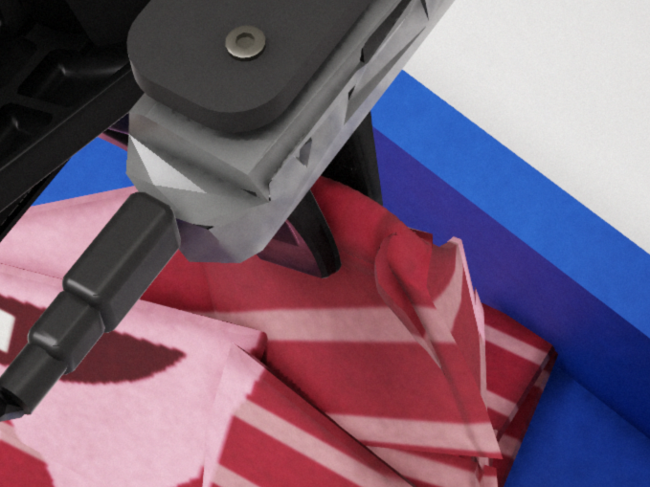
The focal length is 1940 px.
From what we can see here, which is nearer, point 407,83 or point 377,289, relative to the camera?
point 377,289

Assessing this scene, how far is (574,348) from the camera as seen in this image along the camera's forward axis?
2.074 feet

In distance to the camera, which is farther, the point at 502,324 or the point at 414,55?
the point at 414,55

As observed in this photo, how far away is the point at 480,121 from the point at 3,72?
35.2 cm

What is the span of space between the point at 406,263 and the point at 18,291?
0.417ft

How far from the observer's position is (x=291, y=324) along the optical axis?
0.468 m

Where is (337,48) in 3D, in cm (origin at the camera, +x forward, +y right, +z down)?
(28.5, 0.2, -2.9)

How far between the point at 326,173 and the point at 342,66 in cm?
14.4

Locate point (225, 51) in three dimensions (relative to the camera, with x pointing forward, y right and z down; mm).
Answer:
(277, -14, -27)

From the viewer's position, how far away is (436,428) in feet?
1.490

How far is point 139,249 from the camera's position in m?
0.273

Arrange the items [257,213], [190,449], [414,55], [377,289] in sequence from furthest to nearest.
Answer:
[414,55] → [190,449] → [377,289] → [257,213]

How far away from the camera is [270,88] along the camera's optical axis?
273mm

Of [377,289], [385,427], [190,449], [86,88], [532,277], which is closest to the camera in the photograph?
[86,88]

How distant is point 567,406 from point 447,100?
12.6 centimetres

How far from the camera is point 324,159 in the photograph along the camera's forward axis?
29.7 cm

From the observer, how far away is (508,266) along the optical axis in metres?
0.621

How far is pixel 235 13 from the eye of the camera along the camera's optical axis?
280 mm

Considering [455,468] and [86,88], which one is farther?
[455,468]

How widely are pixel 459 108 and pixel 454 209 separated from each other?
95 mm

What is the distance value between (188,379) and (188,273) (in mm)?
27

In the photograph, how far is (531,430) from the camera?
647 mm

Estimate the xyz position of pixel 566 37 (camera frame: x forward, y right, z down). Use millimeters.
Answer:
(715, 89, -76)
